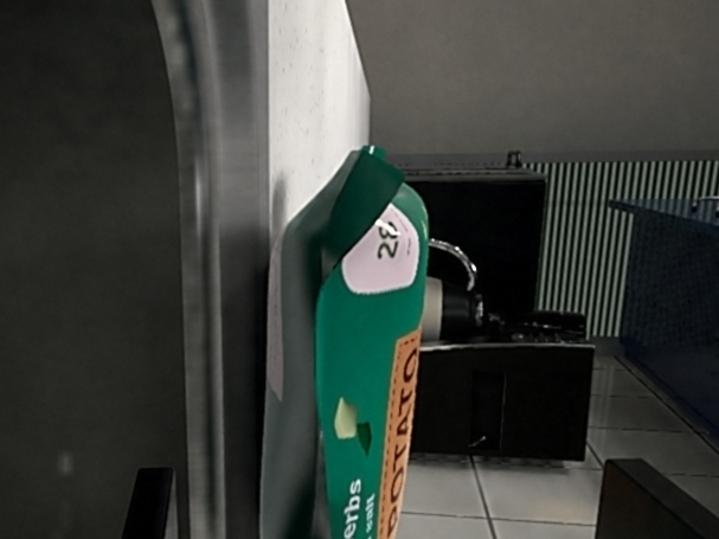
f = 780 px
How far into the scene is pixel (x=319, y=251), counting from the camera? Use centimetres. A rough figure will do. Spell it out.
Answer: Sixteen centimetres
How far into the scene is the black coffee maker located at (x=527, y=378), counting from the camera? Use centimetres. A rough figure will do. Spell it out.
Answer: One hundred twenty-four centimetres
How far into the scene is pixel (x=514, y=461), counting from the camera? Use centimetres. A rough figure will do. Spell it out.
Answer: One hundred thirty-one centimetres
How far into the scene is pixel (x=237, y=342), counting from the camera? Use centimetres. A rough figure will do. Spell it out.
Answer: Twenty-two centimetres
